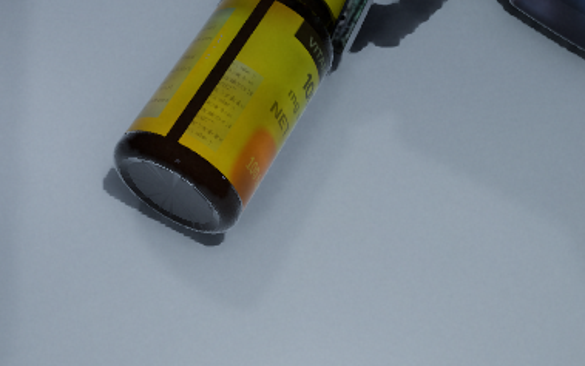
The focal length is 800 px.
Question: Find the depth of pixel (344, 288). (in cm) Leave out the unit.
Answer: 29.8

Question: Could you estimate how far the yellow bottle at (229, 121) is from the camera in cm? Leave out the unit.
Answer: 26.6

Question: Say whether pixel (548, 128) is located less than 20 cm from the camera that shot this. Reply YES or NO.
Answer: NO

Question: Is the camera closer to pixel (261, 90) than to pixel (537, 23)? Reply YES or NO.
Answer: YES

Question: How far off is pixel (87, 247) from whoever took this picture in cm? Leave out the unit.
Answer: 29.2

Question: What's the range from the camera to pixel (383, 306) in cm? Leave out the unit.
Answer: 29.7

